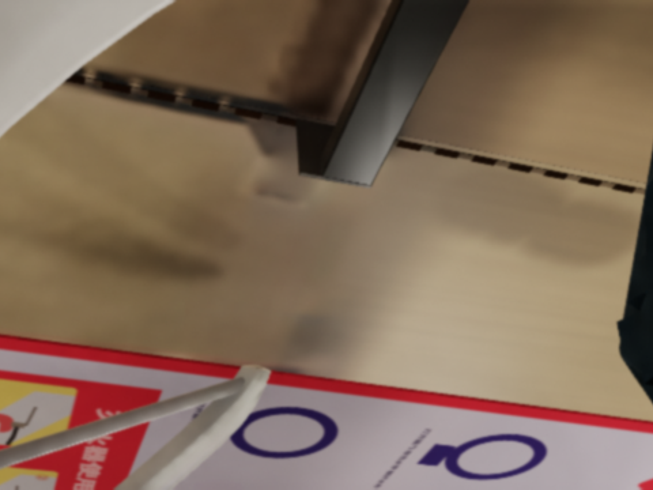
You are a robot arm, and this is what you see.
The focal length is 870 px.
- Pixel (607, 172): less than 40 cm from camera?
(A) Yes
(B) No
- (B) No
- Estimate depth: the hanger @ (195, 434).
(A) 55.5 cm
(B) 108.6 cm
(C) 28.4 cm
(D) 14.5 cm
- (A) 55.5 cm
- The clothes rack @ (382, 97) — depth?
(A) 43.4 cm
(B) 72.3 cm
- (A) 43.4 cm
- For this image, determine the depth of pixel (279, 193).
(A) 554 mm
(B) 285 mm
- (A) 554 mm
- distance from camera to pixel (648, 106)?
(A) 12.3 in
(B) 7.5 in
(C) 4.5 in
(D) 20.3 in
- (D) 20.3 in
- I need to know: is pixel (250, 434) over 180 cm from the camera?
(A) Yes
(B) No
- (B) No
